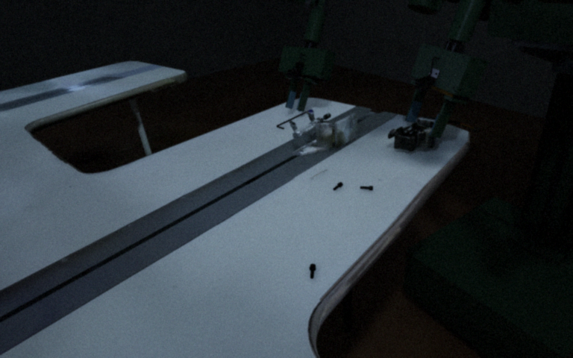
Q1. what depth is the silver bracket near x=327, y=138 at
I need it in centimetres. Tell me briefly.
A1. Relative to the camera, the silver bracket near x=327, y=138 sits at a depth of 85.7 cm.

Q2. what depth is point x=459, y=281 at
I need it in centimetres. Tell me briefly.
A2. Relative to the camera, point x=459, y=281 sits at a depth of 117.7 cm.

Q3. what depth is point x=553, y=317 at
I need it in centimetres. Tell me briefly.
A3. Relative to the camera, point x=553, y=317 sits at a depth of 103.6 cm.

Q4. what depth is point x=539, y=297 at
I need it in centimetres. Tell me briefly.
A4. Relative to the camera, point x=539, y=297 sits at a depth of 109.7 cm.

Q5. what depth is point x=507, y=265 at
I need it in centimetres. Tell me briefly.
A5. Relative to the camera, point x=507, y=265 sits at a depth of 121.2 cm.

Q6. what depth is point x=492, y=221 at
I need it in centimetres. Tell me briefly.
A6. Relative to the camera, point x=492, y=221 sits at a depth of 140.8 cm.

